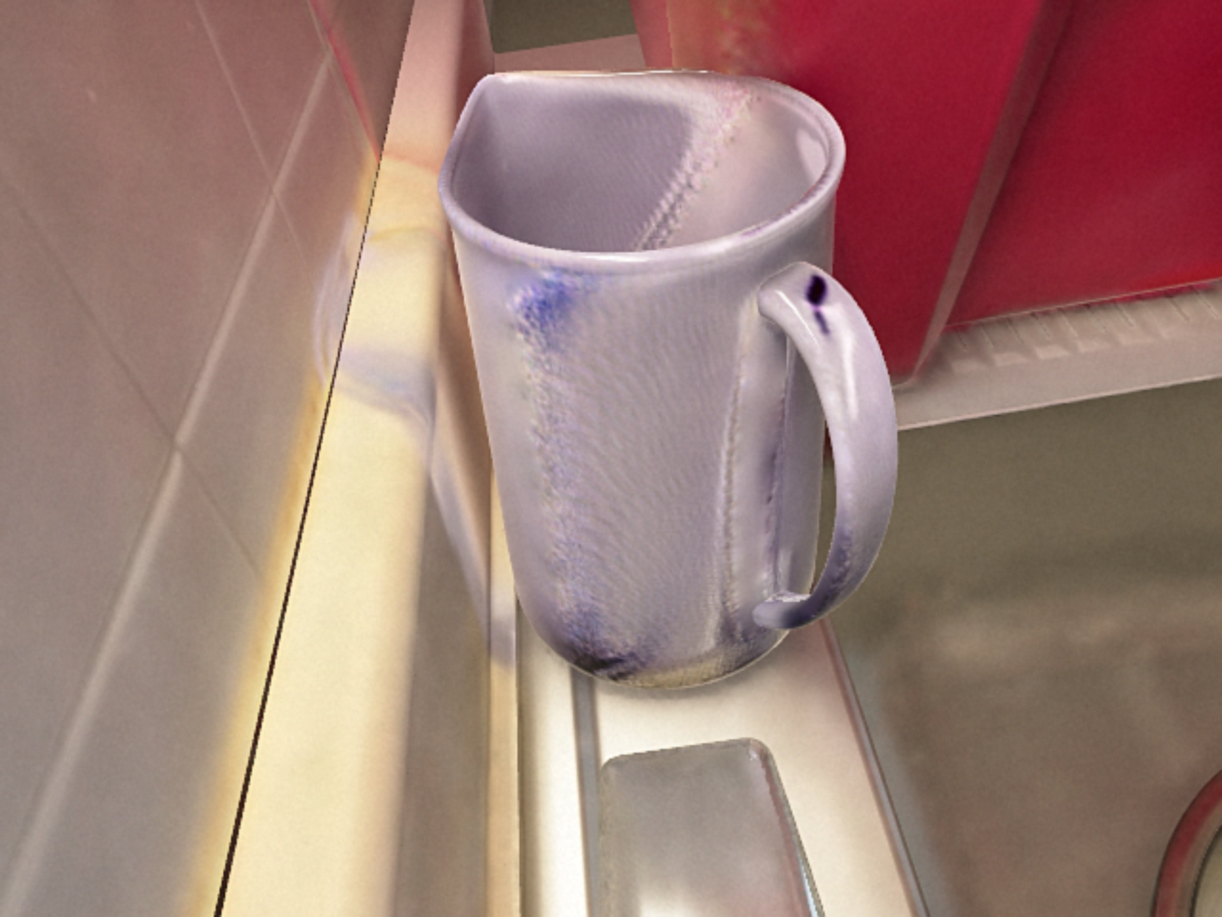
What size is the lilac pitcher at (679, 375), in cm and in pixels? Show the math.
Physical size ≈ 18.6 cm
Edges: (622, 69), (736, 672)
Apparent size = √((736 − 622)² + (672 − 69)²) = 614 px
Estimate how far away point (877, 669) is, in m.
0.434
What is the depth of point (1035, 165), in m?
0.296
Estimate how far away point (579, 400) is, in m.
0.205
